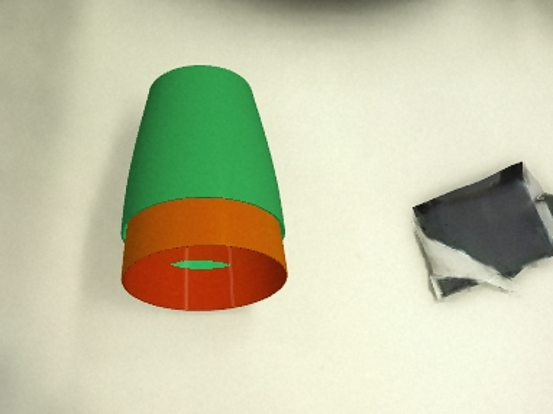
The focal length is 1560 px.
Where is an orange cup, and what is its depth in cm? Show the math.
Pixel: (209, 225)
Endpoints: (123, 254), (285, 254)
Size in pixels = 285 - 123 = 162 px
True size: about 7.4 cm
Depth = focal length * true size / size in pixels = 1560 * 7.4 / 162 = 71.3 cm
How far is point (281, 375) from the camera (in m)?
0.76
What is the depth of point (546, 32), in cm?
84.2
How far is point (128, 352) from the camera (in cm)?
75.6
